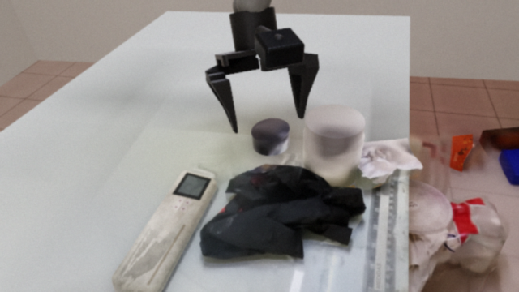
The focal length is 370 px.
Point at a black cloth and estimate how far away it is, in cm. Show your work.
Position in the image: (268, 197)
Opposite edges: (214, 215), (365, 208)
Span in pixels = √((365 - 214)² + (215 - 208)²) = 151 px
Real span ≈ 16.5 cm
Distance from the camera = focal length · real span / span in pixels = 370 · 16.5 / 151 = 40.4 cm
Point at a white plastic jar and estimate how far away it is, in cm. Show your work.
Position in the image: (341, 169)
Opposite edges: (303, 156), (360, 160)
Span in pixels = √((360 - 303)² + (160 - 156)²) = 57 px
Real span ≈ 6.6 cm
Distance from the camera = focal length · real span / span in pixels = 370 · 6.6 / 57 = 42.8 cm
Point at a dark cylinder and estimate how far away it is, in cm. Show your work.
Position in the image: (263, 131)
Opposite edges: (251, 137), (289, 137)
Span in pixels = 289 - 251 = 38 px
Real span ≈ 5.2 cm
Distance from the camera = focal length · real span / span in pixels = 370 · 5.2 / 38 = 50.6 cm
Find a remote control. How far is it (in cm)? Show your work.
Position in the image: (186, 193)
Opposite edges: (147, 223), (184, 248)
Span in pixels = √((184 - 147)² + (248 - 223)²) = 45 px
Real span ≈ 4.8 cm
Distance from the camera = focal length · real span / span in pixels = 370 · 4.8 / 45 = 39.5 cm
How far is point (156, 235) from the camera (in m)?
0.39
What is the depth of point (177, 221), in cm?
40.2
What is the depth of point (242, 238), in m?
0.37
